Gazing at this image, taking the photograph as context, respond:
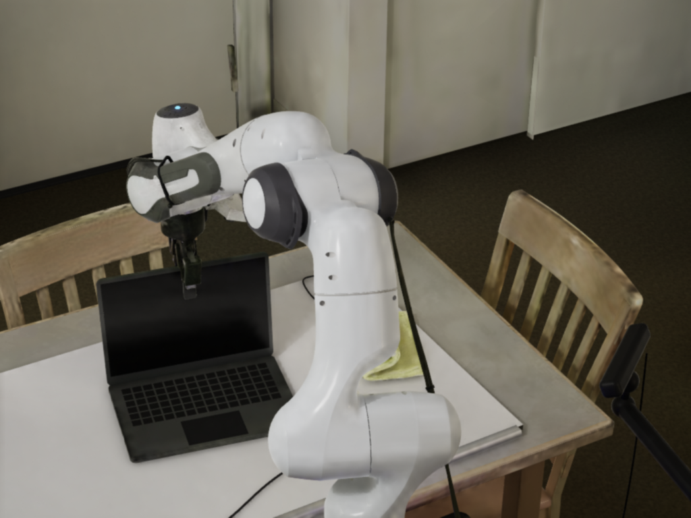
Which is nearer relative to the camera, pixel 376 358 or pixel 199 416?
pixel 376 358

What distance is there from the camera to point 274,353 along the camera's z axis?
276.2 cm

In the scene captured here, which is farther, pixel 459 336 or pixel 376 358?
pixel 459 336

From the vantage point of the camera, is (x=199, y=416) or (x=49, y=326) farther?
(x=49, y=326)

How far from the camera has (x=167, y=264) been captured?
4385mm

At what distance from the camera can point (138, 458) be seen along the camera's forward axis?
2493mm

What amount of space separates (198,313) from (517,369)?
0.591 meters

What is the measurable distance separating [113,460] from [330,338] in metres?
0.716

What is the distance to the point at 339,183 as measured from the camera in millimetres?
1998

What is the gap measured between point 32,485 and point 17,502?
44mm

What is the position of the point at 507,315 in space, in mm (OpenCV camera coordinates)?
(333, 117, 3058)

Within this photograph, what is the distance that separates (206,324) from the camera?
266.3cm

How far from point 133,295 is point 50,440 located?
0.285m

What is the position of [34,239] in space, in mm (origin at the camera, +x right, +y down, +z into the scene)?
(-594, -37, 2850)

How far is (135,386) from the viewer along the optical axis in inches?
104.61

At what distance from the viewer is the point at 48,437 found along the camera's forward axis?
100.54 inches

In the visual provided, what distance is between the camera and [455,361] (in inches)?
107.87

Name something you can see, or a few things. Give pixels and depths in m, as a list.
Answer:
- black laptop [216, 383]: 2.665 m
- chair [593, 268]: 2.811 m
